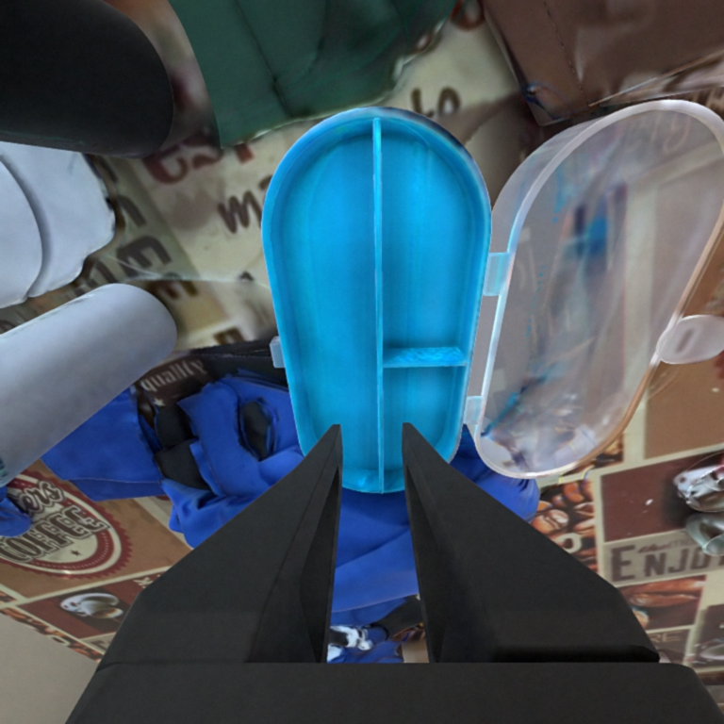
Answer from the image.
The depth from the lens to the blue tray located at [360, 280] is 4.3 in.
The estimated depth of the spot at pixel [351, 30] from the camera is 4.6 in.
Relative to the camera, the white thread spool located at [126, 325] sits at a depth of 5.7 in.
